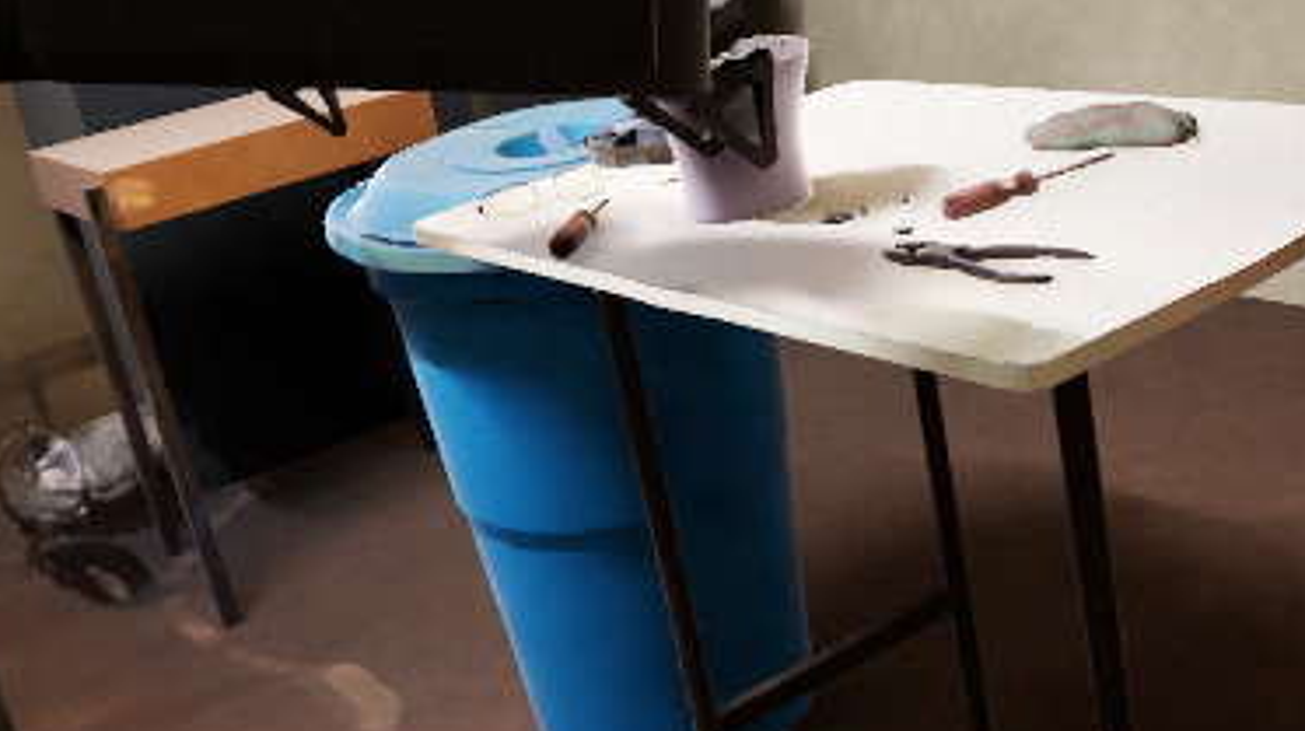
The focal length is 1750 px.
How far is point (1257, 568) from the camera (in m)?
2.555
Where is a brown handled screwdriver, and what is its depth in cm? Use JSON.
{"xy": [988, 197], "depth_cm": 144.7}
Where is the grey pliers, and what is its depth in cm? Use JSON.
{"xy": [939, 257], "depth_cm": 131.9}
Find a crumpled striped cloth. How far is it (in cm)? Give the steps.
Location: (1065, 138)
Endpoints: (1025, 131), (1195, 120)
Apparent span = √((1195 - 1025)² + (131 - 120)²) = 170 px
Real span ≈ 15.8 cm
Distance from the camera = focal length · real span / apparent span = 1750 · 15.8 / 170 = 162.6 cm
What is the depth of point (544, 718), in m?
2.310
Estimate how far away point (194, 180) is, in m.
2.824
